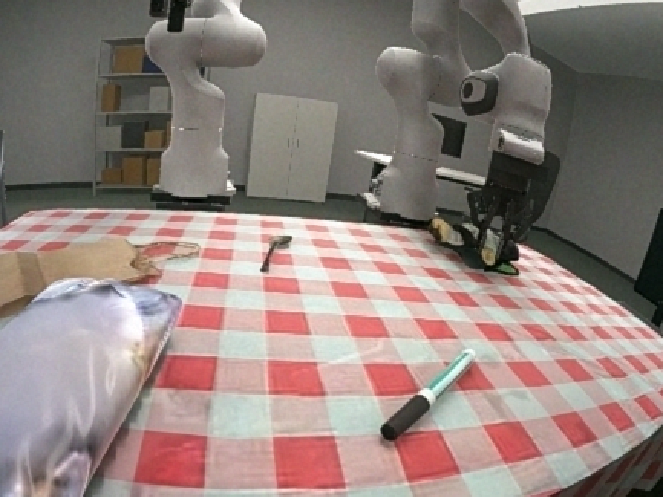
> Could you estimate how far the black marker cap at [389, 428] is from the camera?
The z-distance from the camera to the black marker cap at [389, 428] is 0.22 metres.
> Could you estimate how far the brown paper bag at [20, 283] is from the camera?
The z-distance from the camera to the brown paper bag at [20, 283] is 0.28 metres.
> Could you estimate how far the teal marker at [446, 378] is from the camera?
The z-distance from the camera to the teal marker at [446, 378] is 0.27 metres.
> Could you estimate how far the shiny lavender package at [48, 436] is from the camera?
The z-distance from the camera to the shiny lavender package at [48, 436] is 0.11 metres.
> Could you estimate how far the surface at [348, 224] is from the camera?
The z-distance from the camera to the surface at [348, 224] is 0.72 metres.
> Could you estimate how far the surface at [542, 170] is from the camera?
The z-distance from the camera to the surface at [542, 170] is 0.47 metres.
